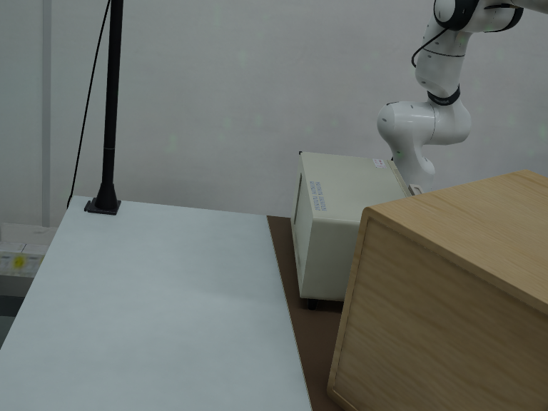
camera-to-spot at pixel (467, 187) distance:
1.06 m.
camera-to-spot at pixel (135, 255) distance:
1.41 m.
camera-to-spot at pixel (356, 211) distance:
1.26 m.
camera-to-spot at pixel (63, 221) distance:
1.51 m.
